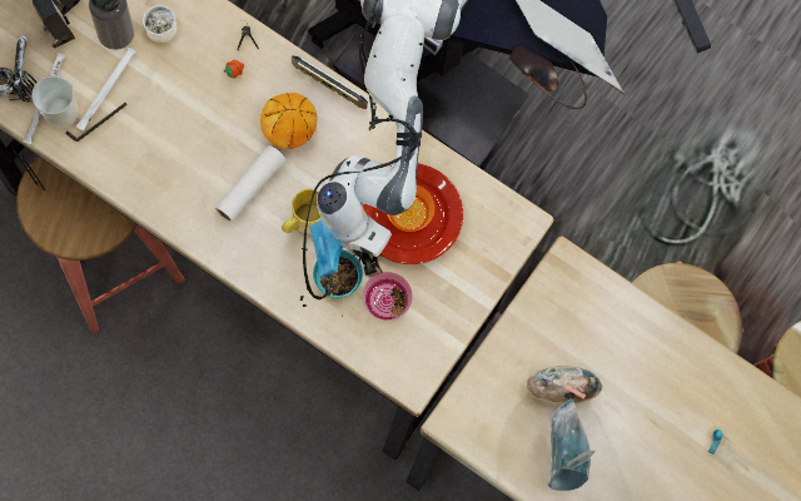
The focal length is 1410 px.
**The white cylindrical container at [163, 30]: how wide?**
0.09 m

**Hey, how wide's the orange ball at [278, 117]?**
0.14 m

